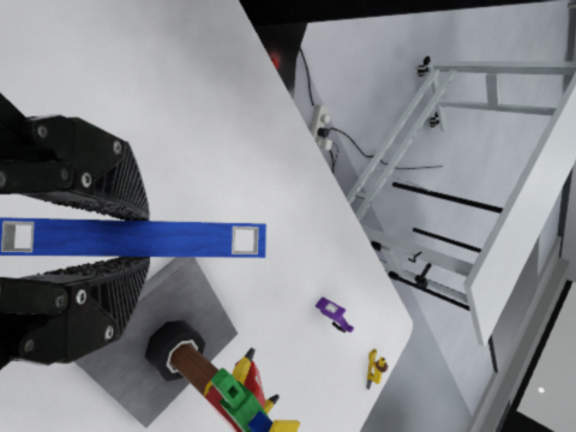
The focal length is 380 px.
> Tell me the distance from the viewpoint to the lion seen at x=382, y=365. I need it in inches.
28.4 in.
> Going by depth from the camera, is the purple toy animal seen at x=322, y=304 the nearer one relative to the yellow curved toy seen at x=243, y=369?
Nope.
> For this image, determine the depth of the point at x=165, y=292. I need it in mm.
338 mm.
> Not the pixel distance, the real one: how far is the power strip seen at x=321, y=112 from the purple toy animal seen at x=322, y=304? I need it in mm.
1167 mm.
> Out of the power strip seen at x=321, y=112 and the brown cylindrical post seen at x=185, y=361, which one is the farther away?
The power strip.
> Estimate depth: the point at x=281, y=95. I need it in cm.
39.6 cm.
